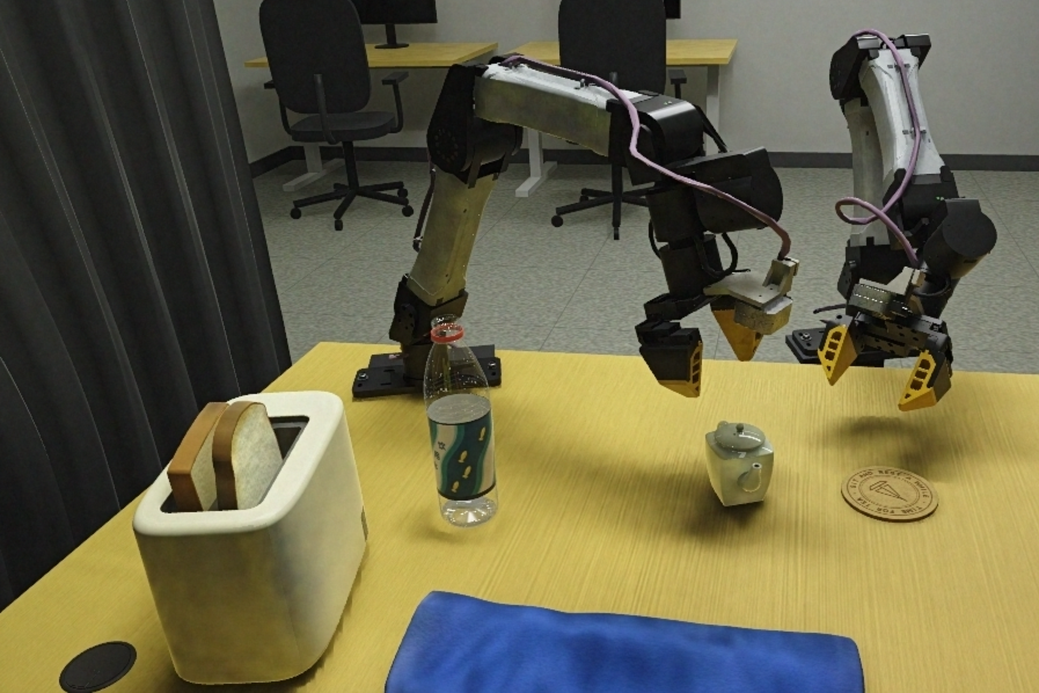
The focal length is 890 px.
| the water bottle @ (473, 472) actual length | 0.22m |
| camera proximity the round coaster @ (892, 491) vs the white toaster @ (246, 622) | the white toaster |
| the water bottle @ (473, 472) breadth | 0.06m |
